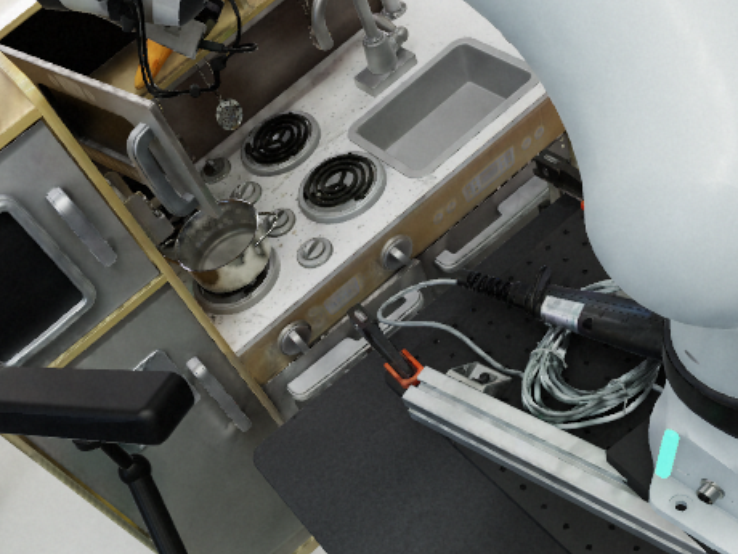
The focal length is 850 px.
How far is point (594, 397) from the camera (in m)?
0.73
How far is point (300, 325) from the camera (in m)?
1.18
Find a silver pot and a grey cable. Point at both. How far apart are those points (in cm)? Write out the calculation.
Silver pot: at (220, 248), depth ≈ 124.1 cm
Grey cable: at (584, 402), depth ≈ 73.7 cm
Difference in the image plane ≈ 41.5 cm
Depth difference = 124.1 − 73.7 = 50.4 cm
Total distance = √(difference in the image plane² + depth difference²) = √(41.5² + 50.4²) = 65.3 cm
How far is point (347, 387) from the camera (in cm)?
87.7
